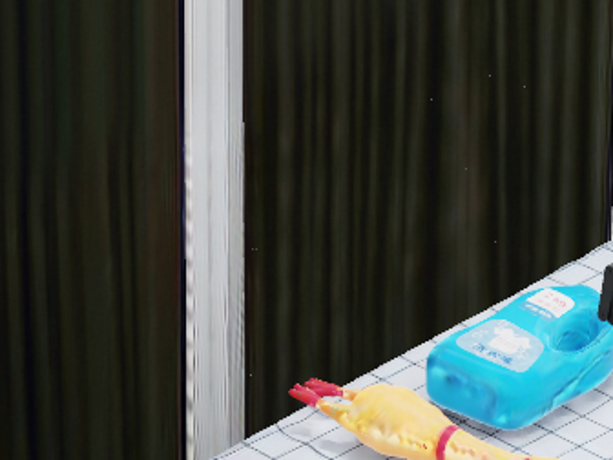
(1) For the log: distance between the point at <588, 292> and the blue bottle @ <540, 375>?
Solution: My estimate is 0.17 metres.
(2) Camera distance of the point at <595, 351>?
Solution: I'd estimate 4.36 metres.
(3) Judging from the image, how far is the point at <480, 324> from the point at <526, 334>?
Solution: I get 0.05 metres.
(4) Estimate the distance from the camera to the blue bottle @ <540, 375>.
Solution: It's about 4.31 metres away.
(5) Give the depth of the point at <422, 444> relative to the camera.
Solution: I'd estimate 4.23 metres.
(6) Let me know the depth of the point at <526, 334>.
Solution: I'd say 4.36 metres.
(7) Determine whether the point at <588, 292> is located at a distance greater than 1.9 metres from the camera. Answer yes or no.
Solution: Yes
